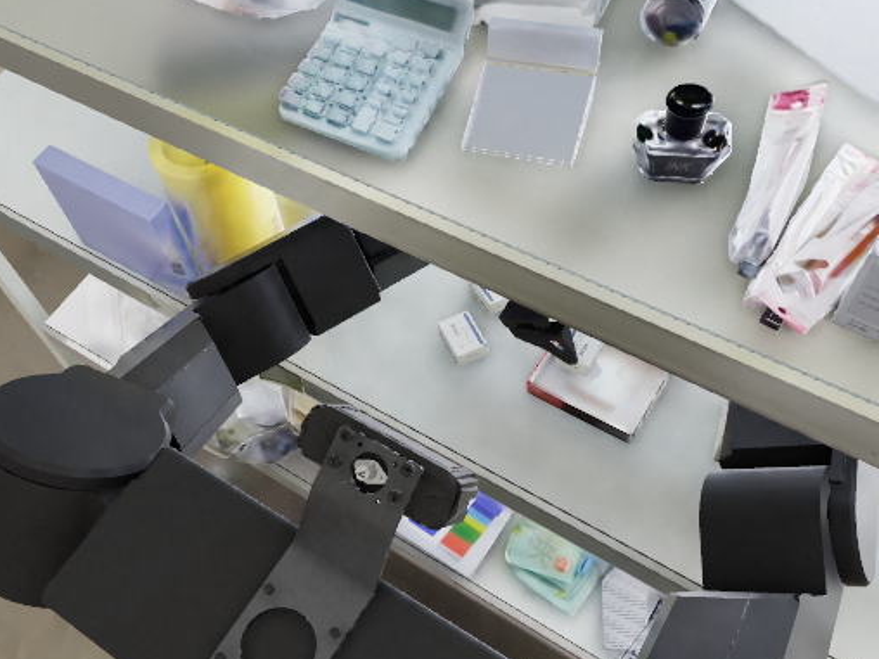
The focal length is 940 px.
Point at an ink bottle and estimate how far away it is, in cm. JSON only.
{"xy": [717, 144], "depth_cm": 64.1}
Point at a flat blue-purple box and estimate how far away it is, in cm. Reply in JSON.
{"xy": [102, 198], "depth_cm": 111.2}
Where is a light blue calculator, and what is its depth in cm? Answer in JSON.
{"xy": [383, 64], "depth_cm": 75.7}
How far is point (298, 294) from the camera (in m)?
0.921
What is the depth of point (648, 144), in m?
0.651
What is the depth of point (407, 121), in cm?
72.9
